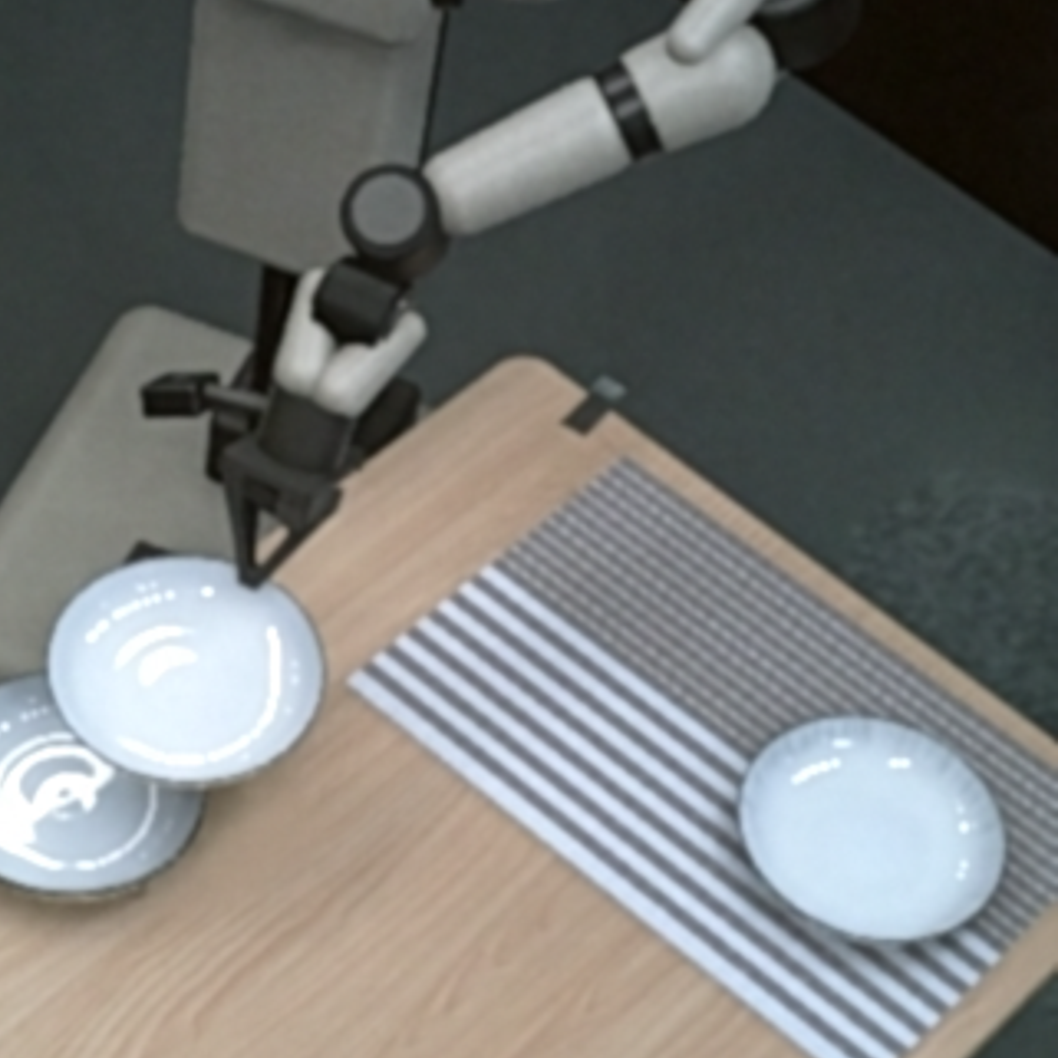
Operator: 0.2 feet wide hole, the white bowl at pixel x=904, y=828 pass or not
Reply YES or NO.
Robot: NO.
